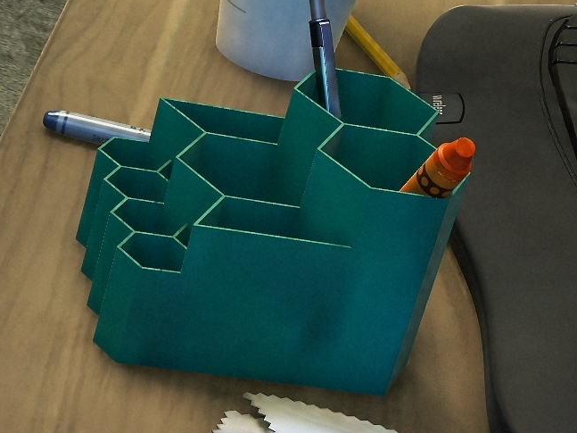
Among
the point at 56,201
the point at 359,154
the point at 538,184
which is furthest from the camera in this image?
the point at 538,184

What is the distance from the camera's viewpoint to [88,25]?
105.8 centimetres

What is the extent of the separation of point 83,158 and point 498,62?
256mm

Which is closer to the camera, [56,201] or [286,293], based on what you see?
[286,293]

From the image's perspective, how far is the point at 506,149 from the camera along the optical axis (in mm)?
989

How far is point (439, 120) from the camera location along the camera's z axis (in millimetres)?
1015

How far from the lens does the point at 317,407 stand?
0.782 meters

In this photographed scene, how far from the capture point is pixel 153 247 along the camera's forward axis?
2.607 ft

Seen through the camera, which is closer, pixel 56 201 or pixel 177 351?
pixel 177 351

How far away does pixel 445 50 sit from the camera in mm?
1103

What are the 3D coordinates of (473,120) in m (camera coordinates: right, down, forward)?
(0.087, -0.045, 1.017)

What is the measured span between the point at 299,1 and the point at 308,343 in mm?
282

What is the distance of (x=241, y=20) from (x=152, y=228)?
25.2cm

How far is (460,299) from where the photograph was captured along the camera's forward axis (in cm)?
90.0

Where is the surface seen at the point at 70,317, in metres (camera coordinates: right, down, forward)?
(-0.081, 0.038, 0.806)

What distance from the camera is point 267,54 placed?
1.051 metres

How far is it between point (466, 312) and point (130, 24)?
0.273 m

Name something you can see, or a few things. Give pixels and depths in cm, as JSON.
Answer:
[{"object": "ballpoint pen", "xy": [319, 39], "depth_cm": 84.9}, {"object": "green hexagonal pen holder", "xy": [288, 252], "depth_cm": 77.5}]
